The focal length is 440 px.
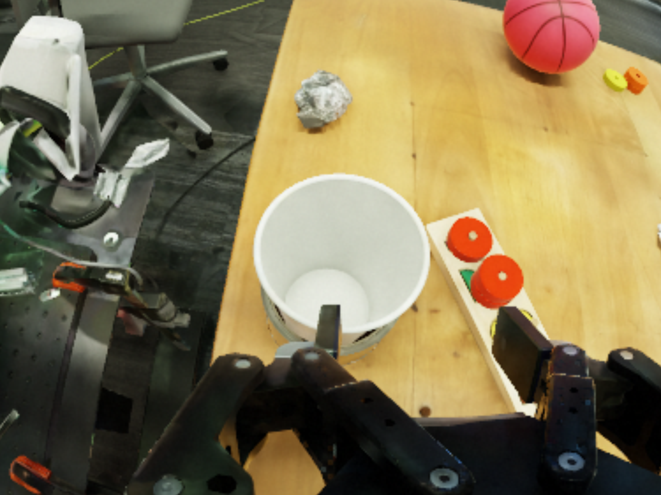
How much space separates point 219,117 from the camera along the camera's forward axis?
1.477 m

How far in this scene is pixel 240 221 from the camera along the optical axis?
1.128 feet

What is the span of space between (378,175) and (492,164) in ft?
0.380

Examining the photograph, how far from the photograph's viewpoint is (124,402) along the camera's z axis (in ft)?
2.963

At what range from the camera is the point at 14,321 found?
397 mm

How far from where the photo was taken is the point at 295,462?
0.881ft

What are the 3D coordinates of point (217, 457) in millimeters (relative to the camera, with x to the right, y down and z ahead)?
(-22, 41, 78)

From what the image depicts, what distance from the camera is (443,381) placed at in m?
0.301

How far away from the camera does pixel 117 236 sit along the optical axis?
0.466 m

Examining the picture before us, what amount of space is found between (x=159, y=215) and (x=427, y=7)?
1.040 metres

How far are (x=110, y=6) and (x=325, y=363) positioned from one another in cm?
126.6

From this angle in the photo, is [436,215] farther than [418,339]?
Yes

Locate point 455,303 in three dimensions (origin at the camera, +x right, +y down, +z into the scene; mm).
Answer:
(96, 44, 329)

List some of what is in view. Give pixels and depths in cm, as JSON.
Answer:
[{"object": "pink basketball", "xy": [570, 34], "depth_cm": 37.9}, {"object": "white paper cup", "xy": [311, 229], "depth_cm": 27.4}]

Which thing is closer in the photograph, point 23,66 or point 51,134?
point 23,66

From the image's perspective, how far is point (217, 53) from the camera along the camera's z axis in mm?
1509

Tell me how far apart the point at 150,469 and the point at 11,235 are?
0.515 metres

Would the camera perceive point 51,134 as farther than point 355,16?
No
